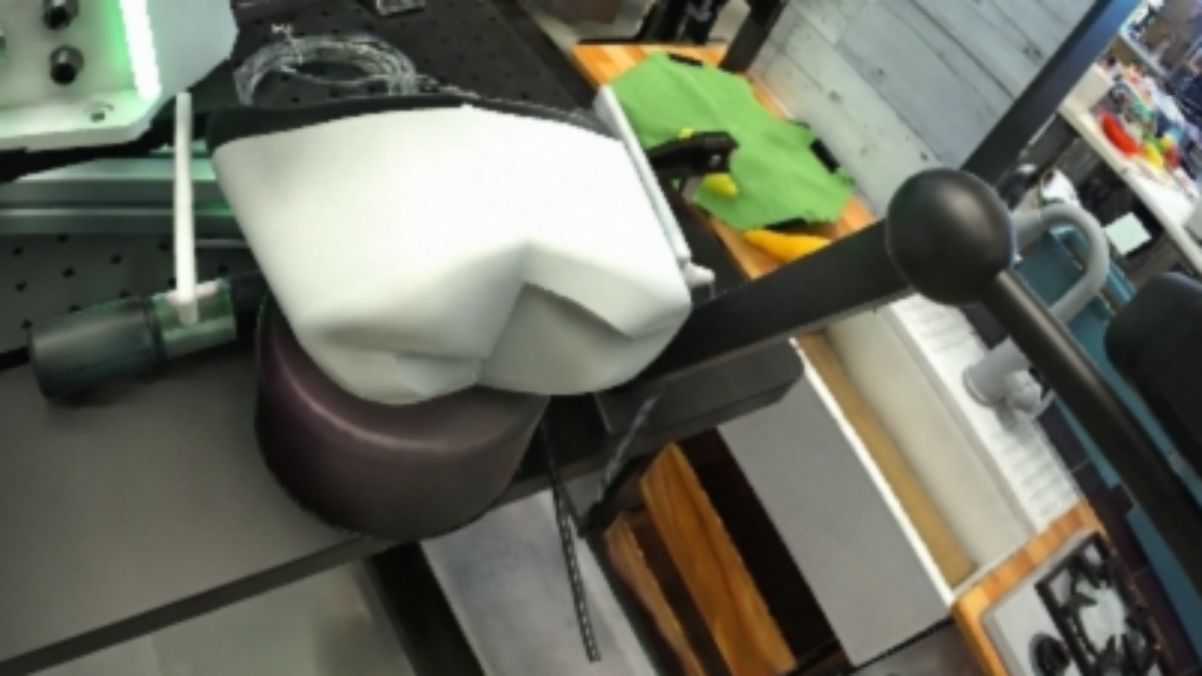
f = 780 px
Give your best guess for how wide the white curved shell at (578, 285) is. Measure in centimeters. 9.8
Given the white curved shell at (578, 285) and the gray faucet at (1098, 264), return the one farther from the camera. gray faucet
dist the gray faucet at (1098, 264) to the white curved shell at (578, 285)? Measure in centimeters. 60.1
